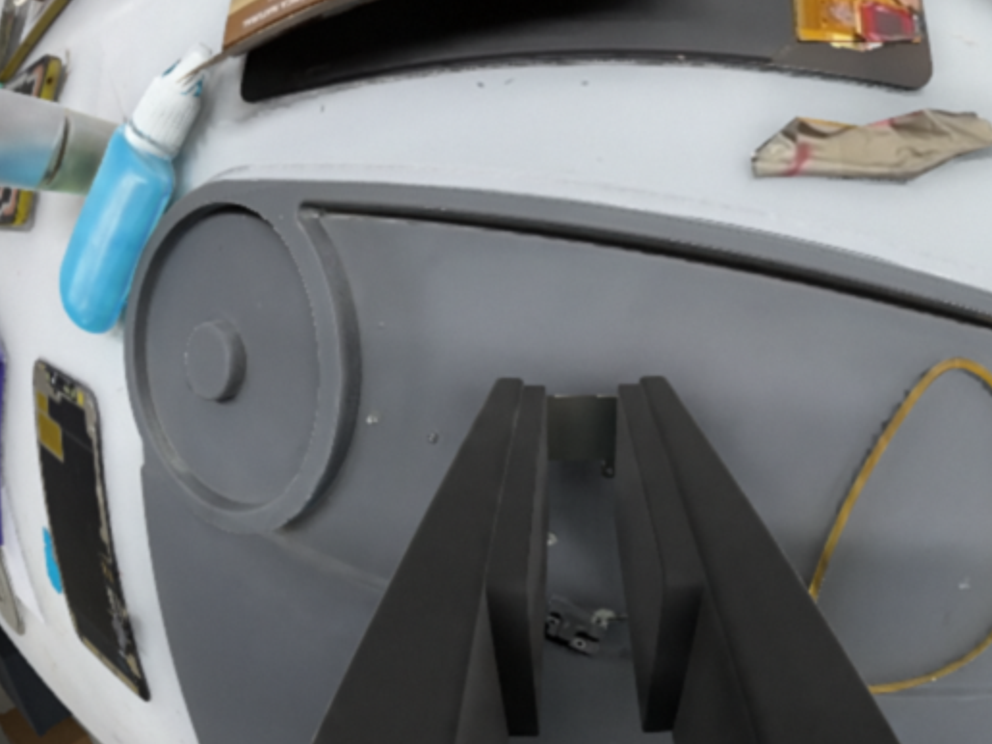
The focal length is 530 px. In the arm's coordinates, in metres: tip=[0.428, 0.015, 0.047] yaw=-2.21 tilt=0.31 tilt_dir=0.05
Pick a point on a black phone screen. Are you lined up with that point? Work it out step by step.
Black phone screen: pixel (62, 486)
Spot straight below the gripper: (597, 429)
Gap right in the picture ≈ -0.216 m
Gap up in the picture ≈ -0.037 m
Picture right, in the arm's axes = (cos(yaw), sin(yaw)) = (cos(-2.21), sin(-2.21)) = (-0.597, -0.803)
Picture up, in the arm's axes = (-sin(yaw), cos(yaw)) = (0.803, -0.597)
Move = gap right × picture right + gap up × picture up = -0.216 × (-0.597, -0.803) + (-0.037) × (0.803, -0.597) = (0.099, 0.196) m
Goal = tip + move = (0.428, 0.015) + (0.099, 0.196) = (0.527, 0.211) m
Length of the move = √(0.099² + 0.196²) = 0.220 m
Lined up (within 0.02 m)? 0.220 ≥ 0.02, so no
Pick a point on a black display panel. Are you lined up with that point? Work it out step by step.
Black display panel: pixel (875, 14)
Spot straight below the gripper: (597, 429)
Gap right in the picture ≈ 0.056 m
Gap up in the picture ≈ 0.079 m
Picture right, in the arm's axes = (cos(yaw), sin(yaw)) = (cos(-2.21), sin(-2.21)) = (-0.597, -0.803)
Picture up, in the arm's axes = (-sin(yaw), cos(yaw)) = (0.803, -0.597)
Move = gap right × picture right + gap up × picture up = 0.056 × (-0.597, -0.803) + 0.079 × (0.803, -0.597) = (0.030, -0.092) m
Goal = tip + move = (0.428, 0.015) + (0.030, -0.092) = (0.458, -0.077) m
Length of the move = √(0.030² + (-0.092)²) = 0.097 m
Lined up (within 0.02 m)? 0.097 ≥ 0.02, so no
